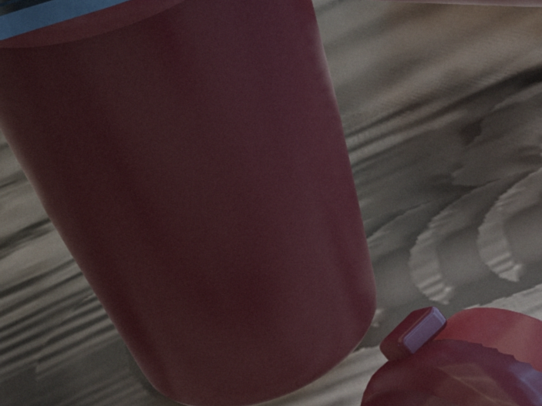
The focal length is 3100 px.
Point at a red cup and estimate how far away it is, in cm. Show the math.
Location: (264, 296)
Edge pixels: (61, 237), (350, 163)
Apparent size = sqrt((350 - 61)**2 + (237 - 163)**2) = 298 px
Actual size ~ 7.0 cm
Depth = focal length * actual size / apparent size = 3100 * 7.0 / 298 = 72.8 cm
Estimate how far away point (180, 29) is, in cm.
67.2
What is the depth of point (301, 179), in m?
0.71
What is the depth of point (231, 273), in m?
0.71
